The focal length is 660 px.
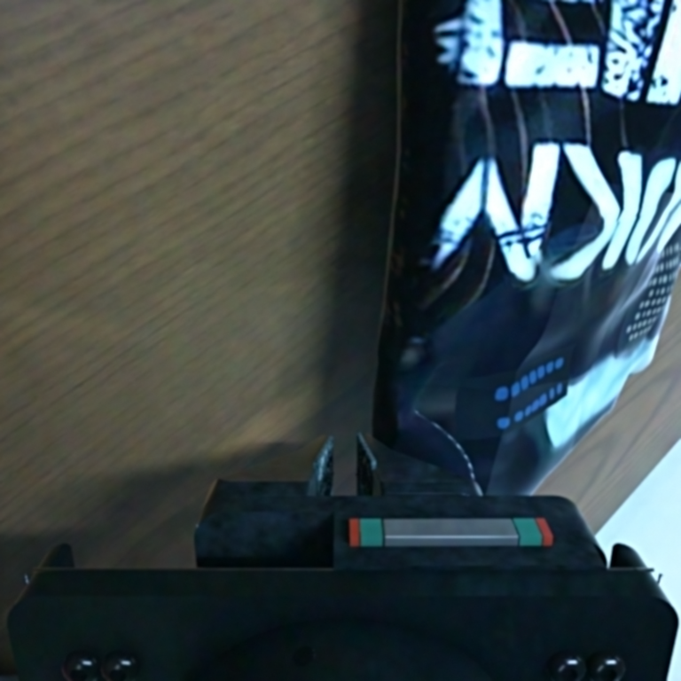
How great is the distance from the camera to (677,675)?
17.77 inches

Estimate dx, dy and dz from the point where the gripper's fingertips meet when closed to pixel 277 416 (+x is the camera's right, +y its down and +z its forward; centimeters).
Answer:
(-2.3, -0.8, 2.9)

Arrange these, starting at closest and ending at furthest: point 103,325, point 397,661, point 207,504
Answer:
1. point 397,661
2. point 207,504
3. point 103,325

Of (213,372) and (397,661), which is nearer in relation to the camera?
(397,661)

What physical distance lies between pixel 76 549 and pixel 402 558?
0.430 feet

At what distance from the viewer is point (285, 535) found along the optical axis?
4.69 inches

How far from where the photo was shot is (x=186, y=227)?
6.99 inches

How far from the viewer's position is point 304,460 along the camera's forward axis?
0.151m

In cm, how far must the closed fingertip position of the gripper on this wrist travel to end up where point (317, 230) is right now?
7.0

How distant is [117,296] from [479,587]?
11.8 cm

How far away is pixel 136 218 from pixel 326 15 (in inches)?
2.96

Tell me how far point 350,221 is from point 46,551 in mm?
135

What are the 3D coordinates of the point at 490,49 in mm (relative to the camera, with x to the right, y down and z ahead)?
(34, -66, 150)

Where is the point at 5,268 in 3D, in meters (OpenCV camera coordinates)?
(-0.077, -0.017, 0.151)

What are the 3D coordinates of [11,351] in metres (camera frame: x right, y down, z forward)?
(-0.080, 0.003, 0.160)

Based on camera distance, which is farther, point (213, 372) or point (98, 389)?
point (213, 372)

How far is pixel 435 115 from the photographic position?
0.523 ft

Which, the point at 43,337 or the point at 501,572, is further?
the point at 43,337

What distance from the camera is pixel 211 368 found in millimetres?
203

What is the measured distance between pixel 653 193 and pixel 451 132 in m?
0.068

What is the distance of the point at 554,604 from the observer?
9.9 centimetres

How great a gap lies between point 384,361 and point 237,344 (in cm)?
4.8

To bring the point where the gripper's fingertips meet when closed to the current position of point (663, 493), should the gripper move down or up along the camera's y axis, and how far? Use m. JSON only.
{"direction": "down", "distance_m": 0.093}

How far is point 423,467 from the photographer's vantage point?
0.464 ft

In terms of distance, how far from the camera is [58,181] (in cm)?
15.1

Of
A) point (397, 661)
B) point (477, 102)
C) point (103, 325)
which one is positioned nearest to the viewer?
point (397, 661)

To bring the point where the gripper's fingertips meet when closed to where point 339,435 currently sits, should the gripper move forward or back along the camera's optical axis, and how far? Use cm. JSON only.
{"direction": "forward", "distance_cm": 5.6}
